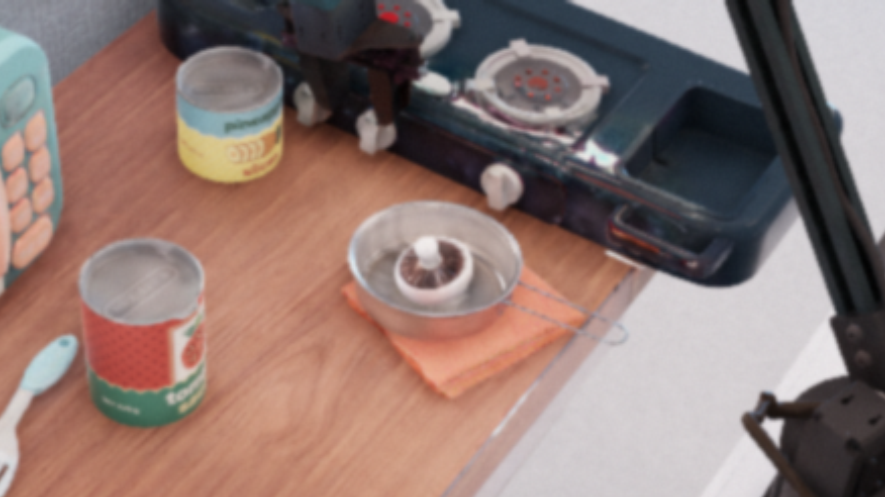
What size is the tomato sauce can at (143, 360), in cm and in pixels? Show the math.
Real size: about 10.3 cm
Endpoints: (139, 238), (146, 428)
Size in pixels = sqrt((146 - 139)^2 + (428 - 238)^2) = 190 px
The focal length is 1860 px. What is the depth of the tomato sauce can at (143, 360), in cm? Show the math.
Depth = focal length * real size / size in pixels = 1860 * 10.3 / 190 = 100.8 cm
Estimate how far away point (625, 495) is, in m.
1.943
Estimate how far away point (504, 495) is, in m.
1.936
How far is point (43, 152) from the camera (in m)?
1.053
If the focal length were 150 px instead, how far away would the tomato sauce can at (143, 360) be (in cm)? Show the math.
Depth = focal length * real size / size in pixels = 150 * 10.3 / 190 = 8.1 cm
